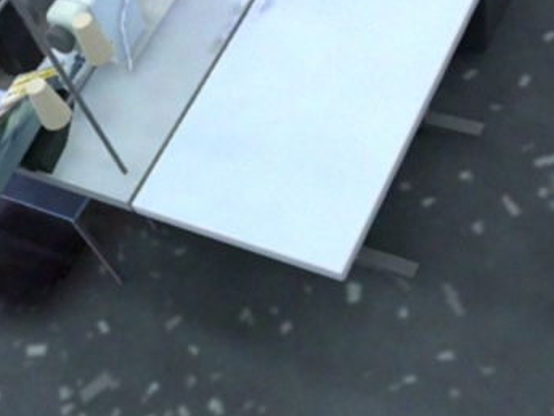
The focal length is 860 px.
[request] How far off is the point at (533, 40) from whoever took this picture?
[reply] 3.00 meters
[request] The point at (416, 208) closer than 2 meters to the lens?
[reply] no
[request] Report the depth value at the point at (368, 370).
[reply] 2.50 meters
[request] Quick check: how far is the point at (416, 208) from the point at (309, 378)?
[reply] 0.64 meters
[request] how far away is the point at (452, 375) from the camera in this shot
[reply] 2.44 meters
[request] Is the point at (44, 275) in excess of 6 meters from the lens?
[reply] no
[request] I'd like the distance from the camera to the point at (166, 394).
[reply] 2.59 meters
